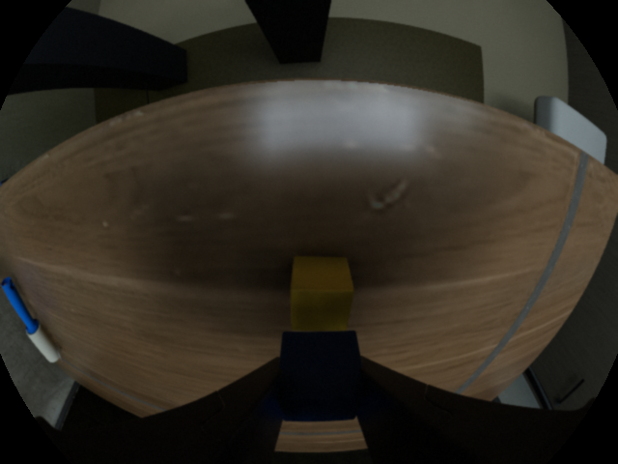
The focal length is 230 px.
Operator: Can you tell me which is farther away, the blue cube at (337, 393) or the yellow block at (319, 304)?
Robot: the yellow block
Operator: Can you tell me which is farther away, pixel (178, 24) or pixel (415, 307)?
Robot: pixel (178, 24)
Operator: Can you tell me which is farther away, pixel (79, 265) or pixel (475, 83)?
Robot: pixel (475, 83)
